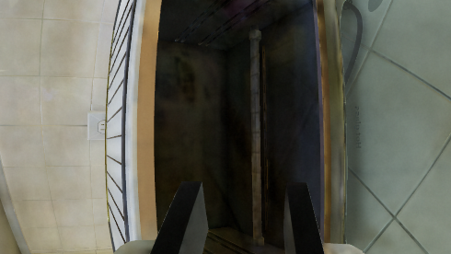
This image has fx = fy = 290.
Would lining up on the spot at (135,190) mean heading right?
nope
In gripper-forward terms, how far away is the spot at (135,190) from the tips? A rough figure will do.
6 cm
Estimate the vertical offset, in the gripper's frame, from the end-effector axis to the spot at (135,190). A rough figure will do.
down: 3 cm
